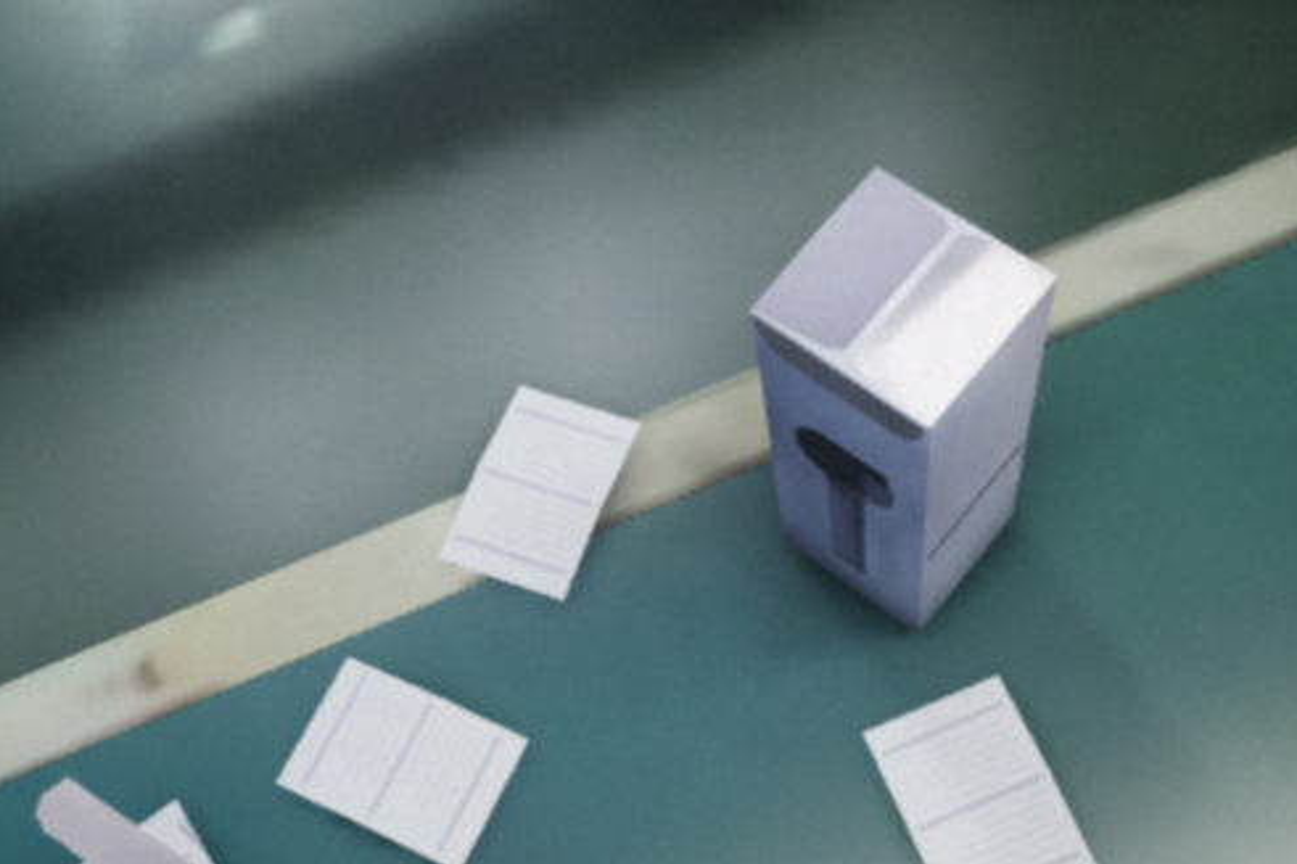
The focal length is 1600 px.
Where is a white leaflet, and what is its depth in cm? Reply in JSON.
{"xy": [371, 749], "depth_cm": 63.0}
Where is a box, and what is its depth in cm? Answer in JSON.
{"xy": [899, 405], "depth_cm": 46.4}
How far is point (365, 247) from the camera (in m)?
0.729
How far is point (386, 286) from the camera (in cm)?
72.0
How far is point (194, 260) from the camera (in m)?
0.737
